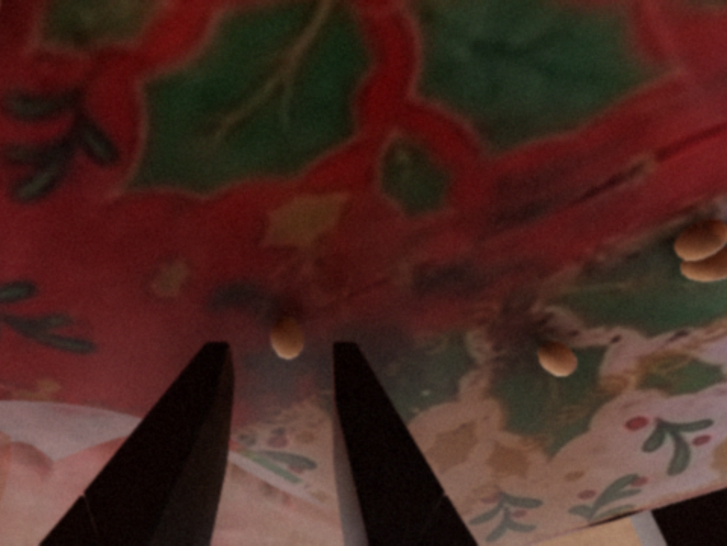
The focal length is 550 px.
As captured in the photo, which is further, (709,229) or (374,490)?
(709,229)

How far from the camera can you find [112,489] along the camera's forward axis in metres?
0.066

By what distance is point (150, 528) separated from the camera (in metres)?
0.061

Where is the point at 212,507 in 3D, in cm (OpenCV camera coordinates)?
(-2.4, 3.7, 8.6)

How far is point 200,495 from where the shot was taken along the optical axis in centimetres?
7.9

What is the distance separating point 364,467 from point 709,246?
65mm

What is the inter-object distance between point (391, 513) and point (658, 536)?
1.270ft

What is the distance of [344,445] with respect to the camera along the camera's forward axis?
7.6 cm

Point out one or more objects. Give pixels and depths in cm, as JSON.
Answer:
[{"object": "bean", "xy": [291, 332], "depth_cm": 9.8}]

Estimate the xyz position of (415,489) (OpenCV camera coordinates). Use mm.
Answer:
(6, 26, 69)

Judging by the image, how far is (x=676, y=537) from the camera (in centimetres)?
35.2

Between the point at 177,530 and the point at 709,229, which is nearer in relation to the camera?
the point at 177,530

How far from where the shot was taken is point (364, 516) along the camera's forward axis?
0.213ft

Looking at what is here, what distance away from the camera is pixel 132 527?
61 millimetres

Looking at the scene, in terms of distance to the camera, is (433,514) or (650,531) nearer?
(433,514)

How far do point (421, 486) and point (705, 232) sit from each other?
0.061 m

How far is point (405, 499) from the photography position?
0.220 feet
